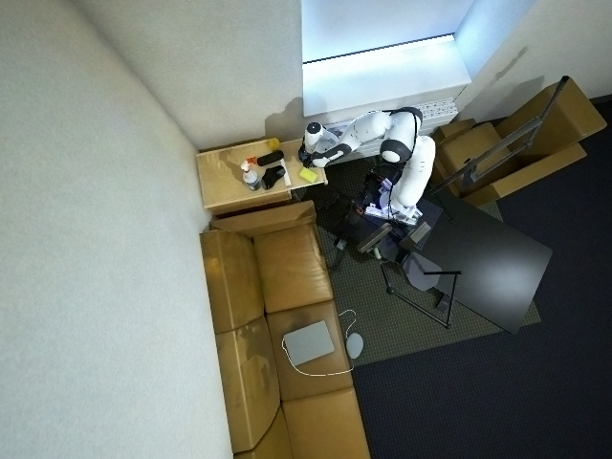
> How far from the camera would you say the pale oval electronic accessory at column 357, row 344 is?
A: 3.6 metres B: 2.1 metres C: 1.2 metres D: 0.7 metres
B
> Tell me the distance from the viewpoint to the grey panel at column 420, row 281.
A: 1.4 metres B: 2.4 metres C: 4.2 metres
A
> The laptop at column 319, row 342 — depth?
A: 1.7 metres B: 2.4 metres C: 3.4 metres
A
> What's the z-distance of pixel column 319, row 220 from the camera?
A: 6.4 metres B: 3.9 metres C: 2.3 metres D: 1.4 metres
C
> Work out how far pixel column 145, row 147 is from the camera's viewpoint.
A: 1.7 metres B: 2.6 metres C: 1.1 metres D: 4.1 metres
C
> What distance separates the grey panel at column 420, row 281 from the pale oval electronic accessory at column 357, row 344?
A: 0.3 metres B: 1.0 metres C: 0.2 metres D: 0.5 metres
B
